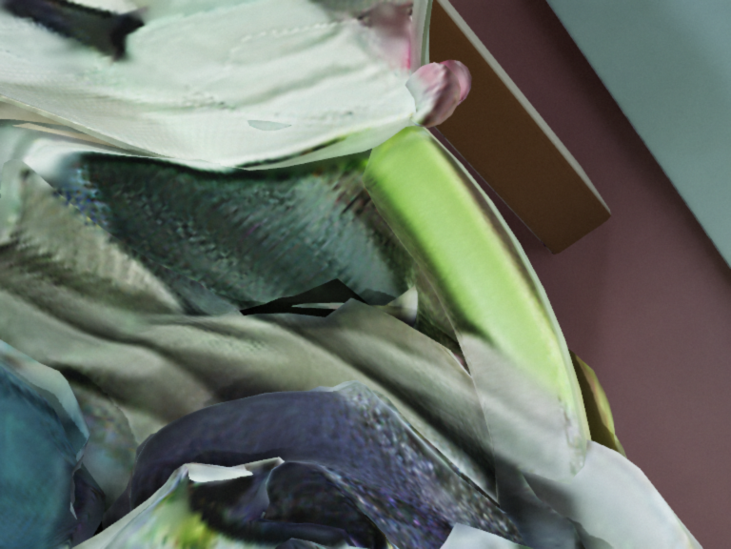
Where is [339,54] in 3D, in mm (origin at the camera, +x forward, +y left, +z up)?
(799, 10, 80)

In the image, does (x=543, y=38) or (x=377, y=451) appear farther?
(x=543, y=38)

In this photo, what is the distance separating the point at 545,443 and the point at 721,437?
570 mm

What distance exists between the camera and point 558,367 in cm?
74.4

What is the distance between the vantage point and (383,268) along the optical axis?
798mm

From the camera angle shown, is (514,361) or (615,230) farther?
(615,230)

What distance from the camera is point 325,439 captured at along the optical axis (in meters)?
0.68

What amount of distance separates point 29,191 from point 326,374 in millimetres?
120

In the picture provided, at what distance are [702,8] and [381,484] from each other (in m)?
0.75

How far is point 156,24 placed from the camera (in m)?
0.80

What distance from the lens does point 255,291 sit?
786 mm

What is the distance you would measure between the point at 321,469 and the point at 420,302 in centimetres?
15.0

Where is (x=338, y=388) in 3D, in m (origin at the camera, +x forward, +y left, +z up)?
(0.702, 0.009, -0.036)

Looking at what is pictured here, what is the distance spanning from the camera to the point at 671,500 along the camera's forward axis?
1.28 metres

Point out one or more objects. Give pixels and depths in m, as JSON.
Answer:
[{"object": "lime green curved strip", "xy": [416, 210], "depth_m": 0.779}, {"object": "small pinkish cloth", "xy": [437, 91], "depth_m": 0.786}]

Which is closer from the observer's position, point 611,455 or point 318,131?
point 611,455

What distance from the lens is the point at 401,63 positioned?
0.80 metres

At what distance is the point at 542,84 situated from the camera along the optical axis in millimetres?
1397
